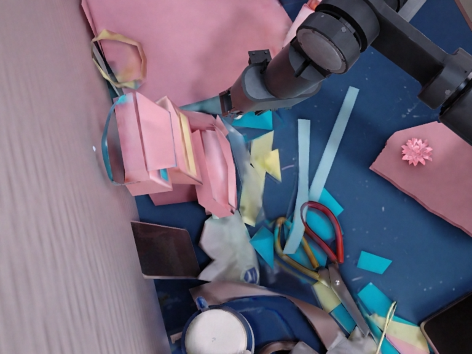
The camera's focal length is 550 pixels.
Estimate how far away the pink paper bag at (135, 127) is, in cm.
65.1
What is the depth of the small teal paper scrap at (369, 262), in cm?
73.3
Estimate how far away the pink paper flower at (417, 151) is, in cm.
78.3
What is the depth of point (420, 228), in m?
0.79
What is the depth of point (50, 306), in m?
0.31
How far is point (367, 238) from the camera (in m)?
0.79
